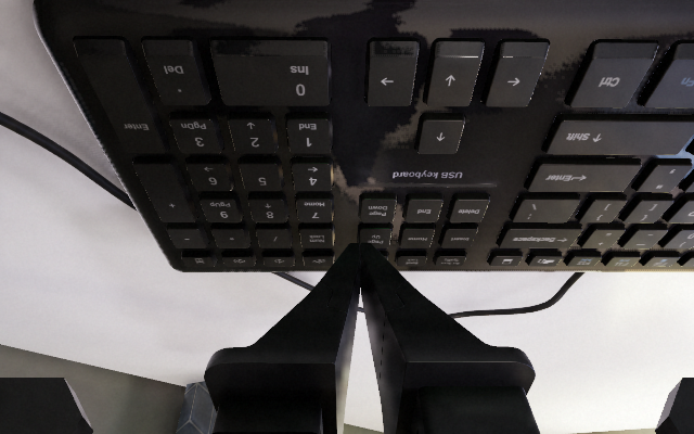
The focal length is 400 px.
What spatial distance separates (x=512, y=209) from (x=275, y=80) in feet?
0.361

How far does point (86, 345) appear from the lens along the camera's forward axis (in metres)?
0.380

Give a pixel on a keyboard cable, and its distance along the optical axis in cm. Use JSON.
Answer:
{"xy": [18, 129], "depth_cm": 13.8}

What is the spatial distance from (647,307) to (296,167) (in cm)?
30.8

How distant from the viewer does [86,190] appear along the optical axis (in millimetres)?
190

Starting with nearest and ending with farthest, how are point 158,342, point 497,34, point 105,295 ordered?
point 497,34 < point 105,295 < point 158,342

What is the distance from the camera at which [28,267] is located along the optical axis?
253 millimetres

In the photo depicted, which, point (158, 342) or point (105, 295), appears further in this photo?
point (158, 342)

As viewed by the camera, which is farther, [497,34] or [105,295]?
[105,295]

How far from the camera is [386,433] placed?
118 millimetres

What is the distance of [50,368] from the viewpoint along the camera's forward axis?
0.417m

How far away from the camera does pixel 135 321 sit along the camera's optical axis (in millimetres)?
330

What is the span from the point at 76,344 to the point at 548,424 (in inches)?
32.23

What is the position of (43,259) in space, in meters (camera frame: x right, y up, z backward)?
(-0.184, -0.026, -0.245)

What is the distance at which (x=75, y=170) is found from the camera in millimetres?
179

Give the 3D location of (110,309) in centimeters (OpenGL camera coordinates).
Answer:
(-18.2, -7.1, -30.9)

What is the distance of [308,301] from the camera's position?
0.359 feet

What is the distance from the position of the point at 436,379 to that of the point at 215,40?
0.106 m
